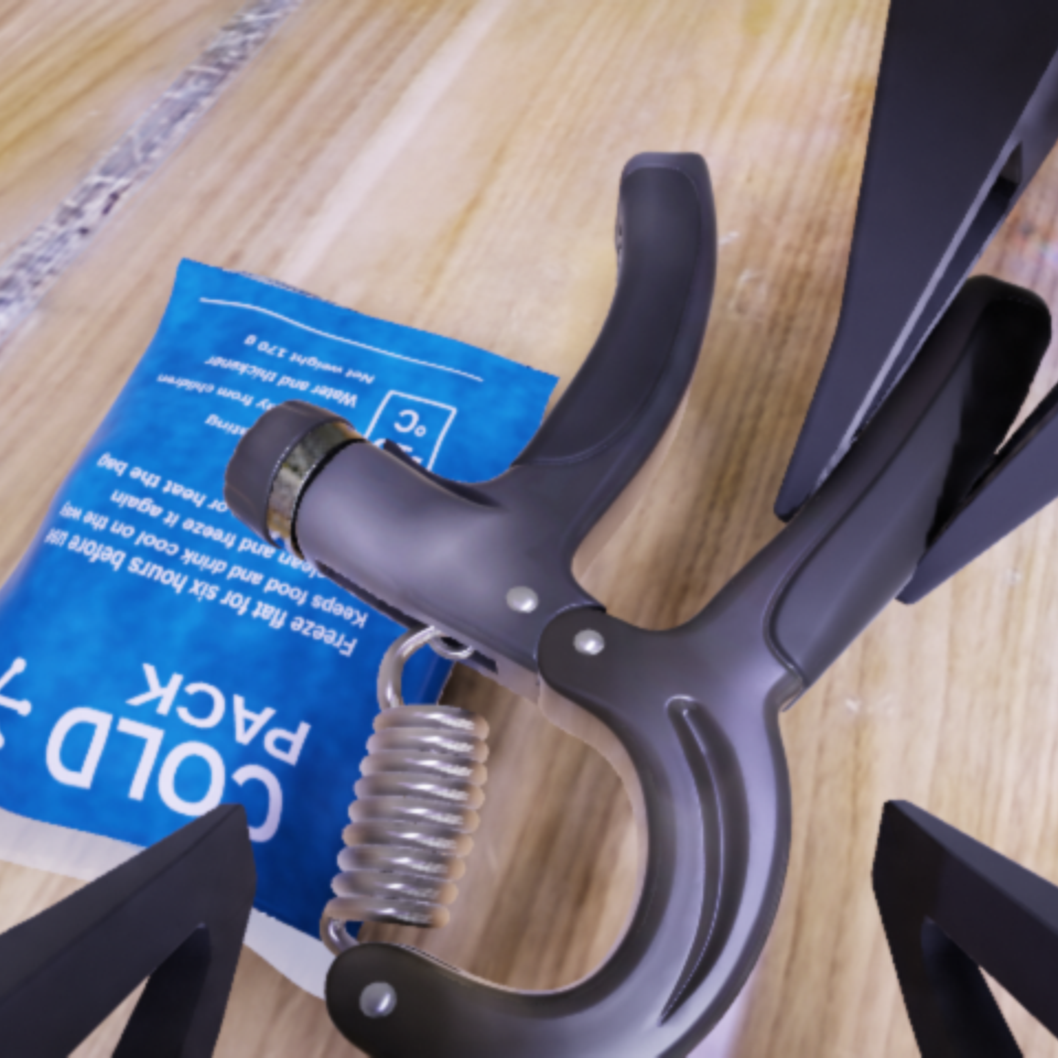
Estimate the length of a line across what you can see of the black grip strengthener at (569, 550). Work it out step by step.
True span ≈ 12.8 cm
Endpoints: (339, 1033), (718, 239)
Span in the image = √((718 - 339)² + (1033 - 239)²) = 880 px
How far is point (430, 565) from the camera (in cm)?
11.9
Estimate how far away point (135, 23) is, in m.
0.341
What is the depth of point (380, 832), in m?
0.104
